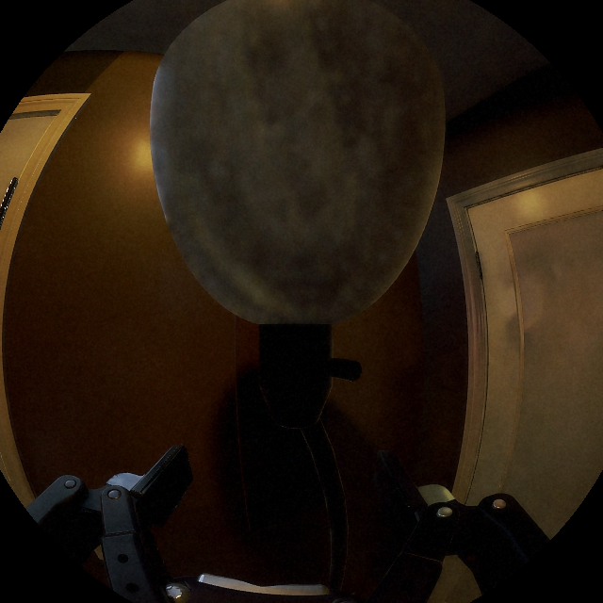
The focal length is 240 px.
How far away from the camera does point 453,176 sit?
0.673m

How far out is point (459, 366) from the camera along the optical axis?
0.650 m

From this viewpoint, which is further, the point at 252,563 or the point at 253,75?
the point at 252,563

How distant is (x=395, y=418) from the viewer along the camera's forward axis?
0.639 m

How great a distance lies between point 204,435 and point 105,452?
186 millimetres

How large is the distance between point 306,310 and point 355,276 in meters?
0.028

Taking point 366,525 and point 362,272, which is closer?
point 362,272

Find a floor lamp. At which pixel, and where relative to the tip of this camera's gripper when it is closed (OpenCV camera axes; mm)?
[299, 204], offset (9, -110, -19)

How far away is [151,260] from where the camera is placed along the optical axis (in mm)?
336

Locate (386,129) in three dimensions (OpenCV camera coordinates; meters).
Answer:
(0.034, -0.068, 0.073)

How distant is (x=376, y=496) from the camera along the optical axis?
0.564 meters

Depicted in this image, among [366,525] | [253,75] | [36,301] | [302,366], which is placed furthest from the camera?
[366,525]

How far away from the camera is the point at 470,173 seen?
61.4 cm

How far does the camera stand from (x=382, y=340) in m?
0.636

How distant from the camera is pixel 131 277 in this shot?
0.314 m

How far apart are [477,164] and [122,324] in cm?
108.8

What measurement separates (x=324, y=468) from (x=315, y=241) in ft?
0.482

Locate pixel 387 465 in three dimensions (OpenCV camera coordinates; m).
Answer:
(0.034, 0.065, 0.074)
